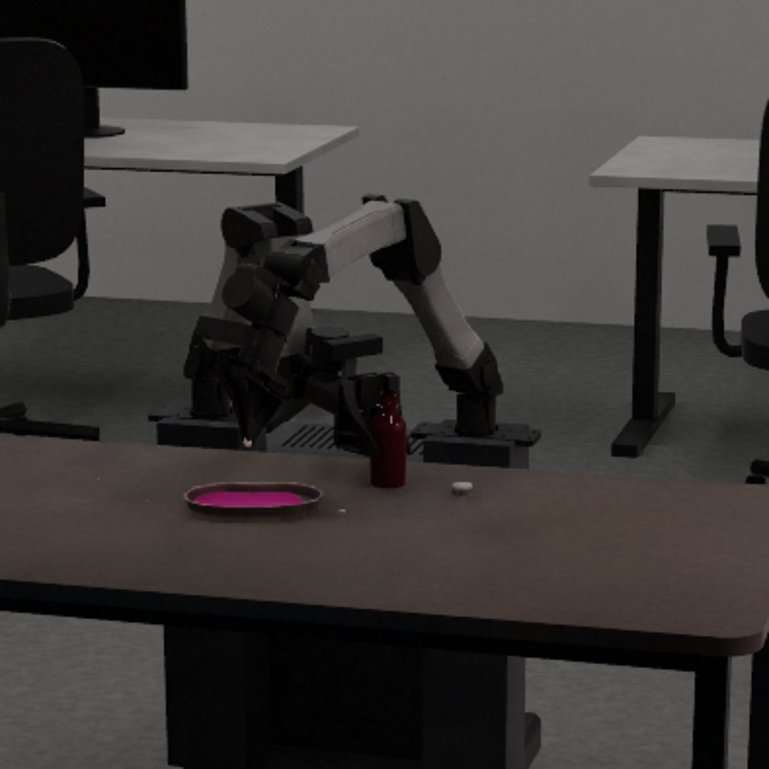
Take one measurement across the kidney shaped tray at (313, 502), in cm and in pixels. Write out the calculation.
Real size ≈ 19.1 cm
Edges: (185, 499), (320, 499)
Apparent size = 320 − 185 = 135 px
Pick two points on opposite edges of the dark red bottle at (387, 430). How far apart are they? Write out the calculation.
Real size ≈ 14.2 cm
Edges: (387, 390), (387, 487)
Apparent size = 487 − 390 = 97 px
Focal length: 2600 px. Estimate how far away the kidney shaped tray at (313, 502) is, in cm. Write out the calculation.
Depth = focal length × real size ÷ apparent size = 2600 × 19.1 ÷ 135 = 367.9 cm
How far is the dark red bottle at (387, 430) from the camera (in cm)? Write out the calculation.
Depth = focal length × real size ÷ apparent size = 2600 × 14.2 ÷ 97 = 380.6 cm
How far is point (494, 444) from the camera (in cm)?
406.0
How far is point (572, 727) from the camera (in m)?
4.946
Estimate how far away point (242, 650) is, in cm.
428.6
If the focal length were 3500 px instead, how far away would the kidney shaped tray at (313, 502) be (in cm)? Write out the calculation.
Depth = focal length × real size ÷ apparent size = 3500 × 19.1 ÷ 135 = 495.2 cm
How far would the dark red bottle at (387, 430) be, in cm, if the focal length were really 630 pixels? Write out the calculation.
Depth = focal length × real size ÷ apparent size = 630 × 14.2 ÷ 97 = 92.2 cm
